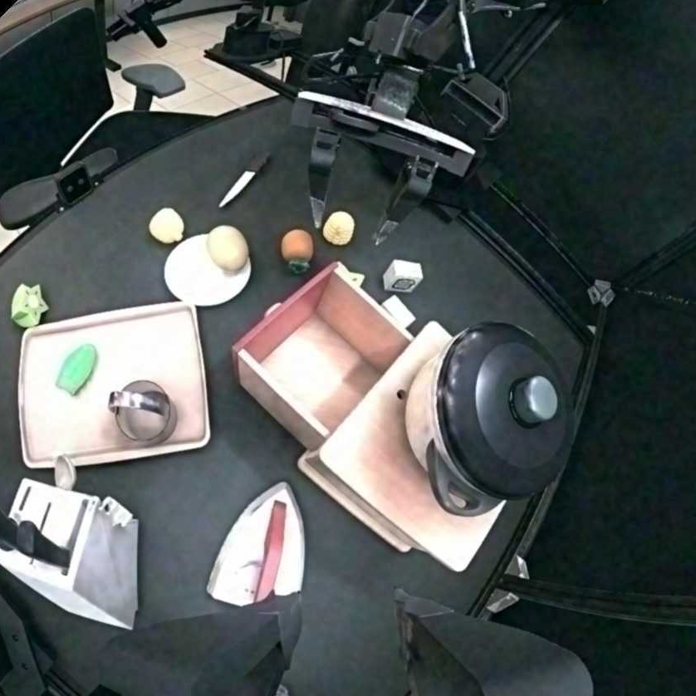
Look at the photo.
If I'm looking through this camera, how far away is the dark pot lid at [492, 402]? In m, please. About 0.183 m.
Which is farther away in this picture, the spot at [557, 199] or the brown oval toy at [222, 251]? The spot at [557, 199].
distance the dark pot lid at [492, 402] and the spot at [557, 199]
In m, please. About 0.582 m.
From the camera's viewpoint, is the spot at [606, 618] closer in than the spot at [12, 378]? Yes.
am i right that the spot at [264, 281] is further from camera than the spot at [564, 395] Yes.
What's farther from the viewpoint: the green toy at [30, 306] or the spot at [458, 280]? The spot at [458, 280].
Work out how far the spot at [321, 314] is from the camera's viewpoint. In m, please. About 0.355 m.
